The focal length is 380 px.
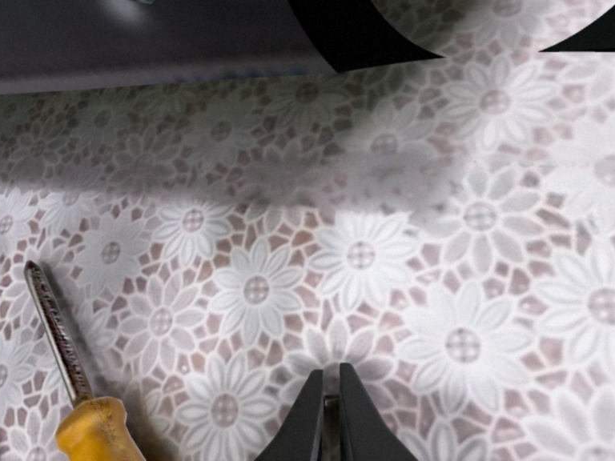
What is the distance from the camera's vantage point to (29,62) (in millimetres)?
23

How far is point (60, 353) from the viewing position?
0.464 feet

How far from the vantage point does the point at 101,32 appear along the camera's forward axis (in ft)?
0.066

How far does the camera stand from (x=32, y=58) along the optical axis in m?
0.023

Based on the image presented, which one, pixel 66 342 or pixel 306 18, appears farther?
pixel 66 342

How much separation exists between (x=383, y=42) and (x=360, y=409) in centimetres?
7.7

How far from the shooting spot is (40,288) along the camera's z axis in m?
0.158

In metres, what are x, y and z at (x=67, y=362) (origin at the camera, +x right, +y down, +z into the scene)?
(-0.080, 0.045, 0.139)

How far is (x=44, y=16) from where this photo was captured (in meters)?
0.021

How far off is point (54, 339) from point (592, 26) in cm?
17.1

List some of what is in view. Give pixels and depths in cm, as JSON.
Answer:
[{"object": "yellow screwdriver", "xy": [101, 442], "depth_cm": 11.9}]

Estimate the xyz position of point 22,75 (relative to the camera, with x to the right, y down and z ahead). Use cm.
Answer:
(-1.7, -0.9, 2.4)

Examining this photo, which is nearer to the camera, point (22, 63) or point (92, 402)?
point (22, 63)

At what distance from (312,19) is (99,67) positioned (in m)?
0.012

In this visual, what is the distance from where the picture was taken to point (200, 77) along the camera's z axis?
0.020 meters

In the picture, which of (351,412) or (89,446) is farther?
(89,446)

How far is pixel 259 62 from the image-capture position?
18mm
